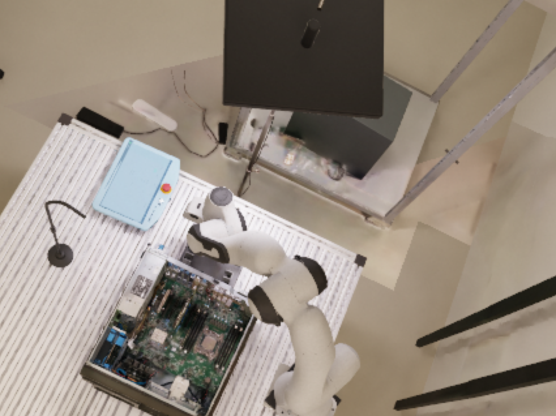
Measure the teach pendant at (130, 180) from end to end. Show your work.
Physical span ~ 23.2 cm
Endpoints: (108, 171), (170, 199)
Apparent span = sqrt((170 - 108)**2 + (199 - 171)**2) = 68 px
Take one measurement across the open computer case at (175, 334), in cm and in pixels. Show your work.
Physical span ~ 46.8 cm
Endpoints: (138, 409), (206, 274)
Apparent span = sqrt((206 - 138)**2 + (409 - 274)**2) = 151 px
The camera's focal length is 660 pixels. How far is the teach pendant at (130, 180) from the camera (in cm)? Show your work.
Depth = focal length * physical span / apparent span = 660 * 23.2 / 68 = 225.2 cm
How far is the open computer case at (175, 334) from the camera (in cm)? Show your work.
Depth = focal length * physical span / apparent span = 660 * 46.8 / 151 = 204.6 cm
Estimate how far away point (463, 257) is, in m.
3.31
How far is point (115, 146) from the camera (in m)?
2.35
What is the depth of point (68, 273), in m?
2.20
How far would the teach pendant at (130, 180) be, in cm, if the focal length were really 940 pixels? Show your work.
Depth = focal length * physical span / apparent span = 940 * 23.2 / 68 = 320.7 cm
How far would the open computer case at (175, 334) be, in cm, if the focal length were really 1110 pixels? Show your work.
Depth = focal length * physical span / apparent span = 1110 * 46.8 / 151 = 344.0 cm
